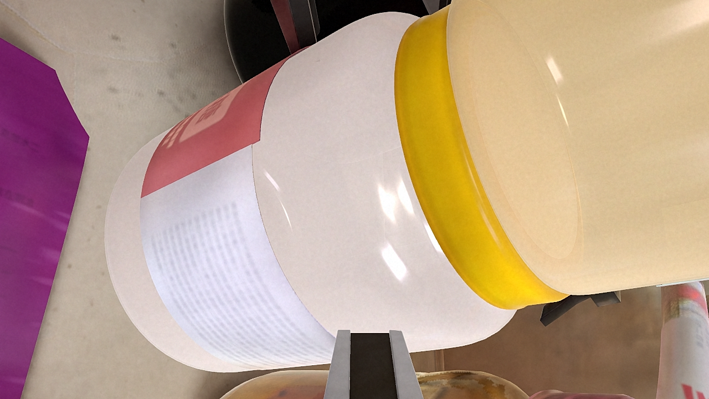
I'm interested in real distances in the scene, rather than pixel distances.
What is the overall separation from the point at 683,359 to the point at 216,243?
185 mm

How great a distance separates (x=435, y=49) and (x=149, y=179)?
0.139 metres

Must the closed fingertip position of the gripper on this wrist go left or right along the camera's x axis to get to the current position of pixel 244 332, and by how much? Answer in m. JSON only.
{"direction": "left", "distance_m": 0.050}

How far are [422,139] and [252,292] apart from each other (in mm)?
87

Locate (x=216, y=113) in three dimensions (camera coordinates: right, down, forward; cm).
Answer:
(-5.7, -3.6, 22.6)

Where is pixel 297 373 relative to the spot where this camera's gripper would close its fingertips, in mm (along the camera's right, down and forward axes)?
(-38, 42, 119)

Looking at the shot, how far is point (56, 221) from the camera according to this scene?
0.269 metres

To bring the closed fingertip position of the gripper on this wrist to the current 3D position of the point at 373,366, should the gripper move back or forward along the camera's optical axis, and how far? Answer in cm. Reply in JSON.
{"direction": "back", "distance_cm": 2.2}

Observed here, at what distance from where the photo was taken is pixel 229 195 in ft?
0.652

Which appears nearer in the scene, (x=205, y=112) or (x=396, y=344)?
(x=396, y=344)

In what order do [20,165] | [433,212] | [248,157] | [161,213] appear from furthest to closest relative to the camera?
[20,165] > [161,213] > [248,157] > [433,212]

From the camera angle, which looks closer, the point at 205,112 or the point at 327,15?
the point at 205,112

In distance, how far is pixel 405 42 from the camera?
0.184 metres

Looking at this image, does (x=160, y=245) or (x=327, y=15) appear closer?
(x=160, y=245)

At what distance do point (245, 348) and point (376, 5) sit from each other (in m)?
0.194

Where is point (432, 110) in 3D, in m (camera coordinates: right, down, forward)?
(0.023, -0.027, 0.163)

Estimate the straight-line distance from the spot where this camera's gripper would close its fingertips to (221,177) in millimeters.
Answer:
86

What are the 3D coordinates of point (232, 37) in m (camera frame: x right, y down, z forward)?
(-0.083, -0.110, 0.370)

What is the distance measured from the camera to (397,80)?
0.572 feet

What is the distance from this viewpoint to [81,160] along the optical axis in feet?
0.942

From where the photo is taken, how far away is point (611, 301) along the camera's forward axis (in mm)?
295

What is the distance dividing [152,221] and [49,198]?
77 mm

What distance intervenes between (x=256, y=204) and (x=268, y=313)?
44mm

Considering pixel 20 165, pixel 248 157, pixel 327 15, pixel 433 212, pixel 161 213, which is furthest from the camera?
pixel 327 15

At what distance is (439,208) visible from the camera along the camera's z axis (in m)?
0.166

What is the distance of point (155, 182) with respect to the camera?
233 millimetres

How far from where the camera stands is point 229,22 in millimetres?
371
